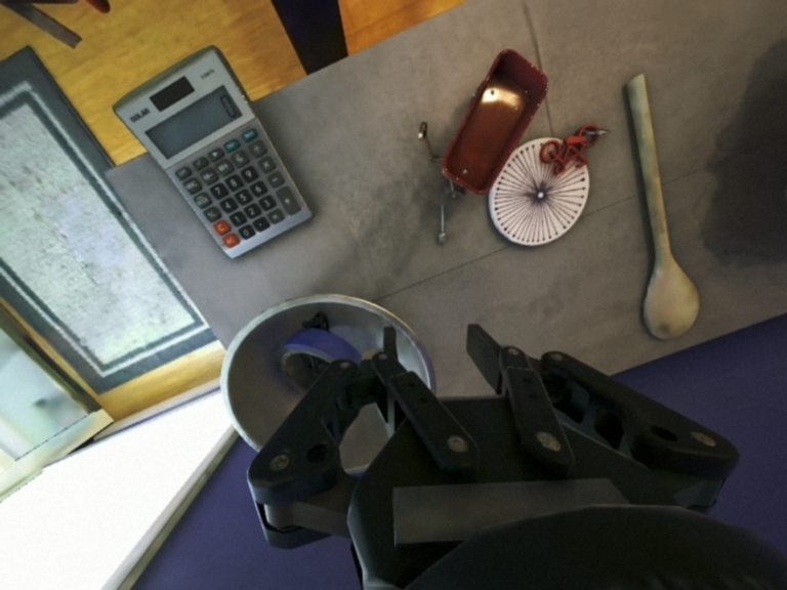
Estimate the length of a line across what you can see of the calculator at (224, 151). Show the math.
Real size ≈ 10.1 cm
Opposite edges: (174, 182), (266, 127)
Size in the image = √((266 − 174)² + (182 − 127)²) = 107 px
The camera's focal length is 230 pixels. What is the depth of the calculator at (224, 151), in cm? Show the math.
Depth = focal length × real size ÷ size in the image = 230 × 10.1 ÷ 107 = 21.7 cm
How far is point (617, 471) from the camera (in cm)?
6.3
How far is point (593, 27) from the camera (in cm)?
21.4
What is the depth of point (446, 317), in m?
0.28
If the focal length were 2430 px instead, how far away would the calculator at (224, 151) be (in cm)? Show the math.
Depth = focal length × real size ÷ size in the image = 2430 × 10.1 ÷ 107 = 229.4 cm
